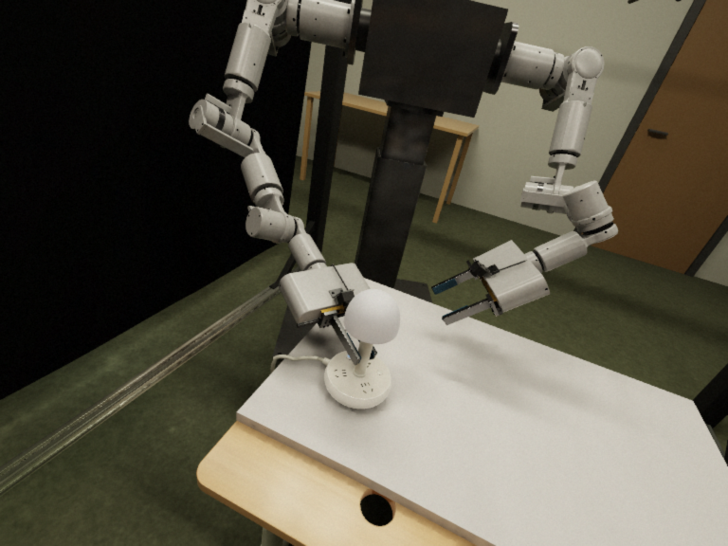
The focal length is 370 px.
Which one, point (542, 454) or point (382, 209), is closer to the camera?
point (542, 454)

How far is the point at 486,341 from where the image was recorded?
84.3cm

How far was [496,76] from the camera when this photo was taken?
90.0 centimetres

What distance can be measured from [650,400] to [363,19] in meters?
1.066

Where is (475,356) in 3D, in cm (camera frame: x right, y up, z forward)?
(24.1, -18.1, 79.0)

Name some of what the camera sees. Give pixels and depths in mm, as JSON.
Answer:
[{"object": "white table lamp", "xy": [366, 318], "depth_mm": 530}]

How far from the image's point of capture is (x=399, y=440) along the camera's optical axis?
58.3 cm

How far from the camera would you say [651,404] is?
2.504 ft

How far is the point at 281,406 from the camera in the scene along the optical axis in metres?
0.597

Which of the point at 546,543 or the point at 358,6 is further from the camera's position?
the point at 358,6

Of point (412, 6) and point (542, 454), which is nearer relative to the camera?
point (542, 454)

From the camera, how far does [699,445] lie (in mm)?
690

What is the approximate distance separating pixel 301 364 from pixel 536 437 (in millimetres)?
435

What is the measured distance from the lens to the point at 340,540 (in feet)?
1.536

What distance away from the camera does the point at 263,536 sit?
820 mm

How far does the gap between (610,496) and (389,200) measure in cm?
81.0

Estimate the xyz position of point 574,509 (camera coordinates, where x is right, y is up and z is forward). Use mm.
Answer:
(310, -348, 538)

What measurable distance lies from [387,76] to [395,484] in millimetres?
861
